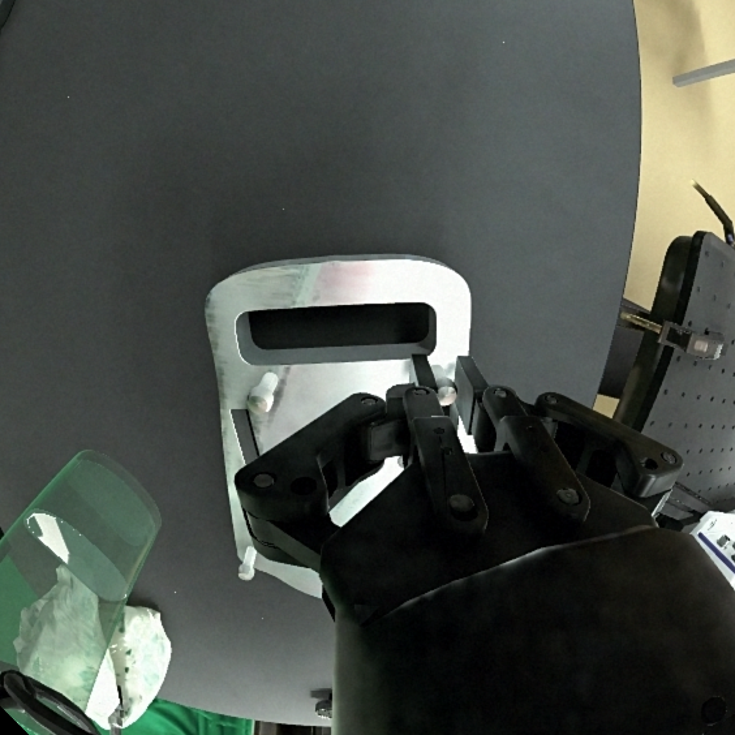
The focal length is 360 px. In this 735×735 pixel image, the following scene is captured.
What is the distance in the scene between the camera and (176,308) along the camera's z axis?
0.640 ft

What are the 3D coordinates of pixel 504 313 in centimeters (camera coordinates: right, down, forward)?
(8.3, -3.2, 20.7)

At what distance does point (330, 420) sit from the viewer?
4.19 inches

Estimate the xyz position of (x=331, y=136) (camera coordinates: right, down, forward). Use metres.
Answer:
(-0.021, -0.123, 0.165)

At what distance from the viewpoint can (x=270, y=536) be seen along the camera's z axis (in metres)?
0.082

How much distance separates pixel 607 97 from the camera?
15.3 cm

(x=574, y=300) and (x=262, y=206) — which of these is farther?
(x=574, y=300)

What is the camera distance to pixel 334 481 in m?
0.106

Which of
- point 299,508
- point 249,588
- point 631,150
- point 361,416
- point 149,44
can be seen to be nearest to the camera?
point 299,508

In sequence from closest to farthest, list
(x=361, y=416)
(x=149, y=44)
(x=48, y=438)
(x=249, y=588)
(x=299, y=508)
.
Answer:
(x=299, y=508) < (x=361, y=416) < (x=149, y=44) < (x=48, y=438) < (x=249, y=588)

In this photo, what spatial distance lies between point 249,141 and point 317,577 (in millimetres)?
304

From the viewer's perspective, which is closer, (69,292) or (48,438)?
(69,292)

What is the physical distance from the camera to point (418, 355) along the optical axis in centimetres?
16.2

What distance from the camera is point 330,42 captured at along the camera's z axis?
143 millimetres

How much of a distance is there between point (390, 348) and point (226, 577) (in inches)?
10.82

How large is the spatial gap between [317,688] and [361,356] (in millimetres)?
567

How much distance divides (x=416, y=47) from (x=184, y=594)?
19.79 inches

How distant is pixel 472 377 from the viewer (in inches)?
5.53

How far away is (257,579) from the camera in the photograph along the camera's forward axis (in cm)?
28.6

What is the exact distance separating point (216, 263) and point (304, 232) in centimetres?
5.4

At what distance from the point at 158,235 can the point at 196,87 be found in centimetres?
9.1

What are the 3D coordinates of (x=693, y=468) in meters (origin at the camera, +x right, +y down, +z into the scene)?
(0.355, 0.118, 0.270)

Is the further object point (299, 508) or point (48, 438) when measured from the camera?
point (48, 438)
